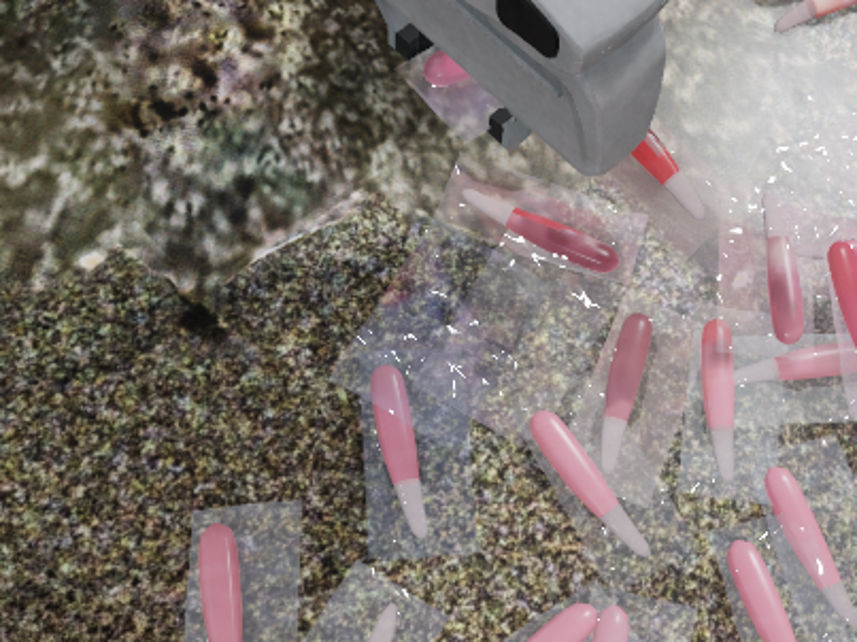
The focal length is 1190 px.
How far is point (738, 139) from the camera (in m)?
0.752
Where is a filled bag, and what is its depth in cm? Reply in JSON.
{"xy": [492, 196], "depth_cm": 68.4}
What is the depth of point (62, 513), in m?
0.600
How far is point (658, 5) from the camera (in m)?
0.472
